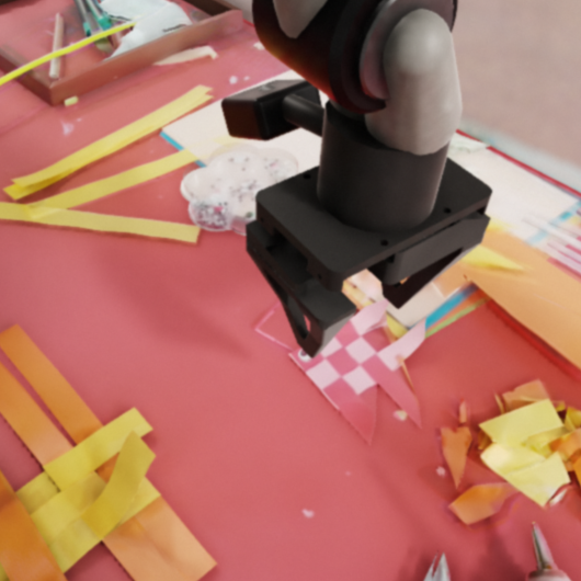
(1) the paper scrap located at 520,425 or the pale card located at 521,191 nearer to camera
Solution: The paper scrap is in front.
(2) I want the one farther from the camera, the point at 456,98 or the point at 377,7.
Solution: The point at 456,98, I'd say.
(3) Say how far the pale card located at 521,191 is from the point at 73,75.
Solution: roughly 41.7 cm
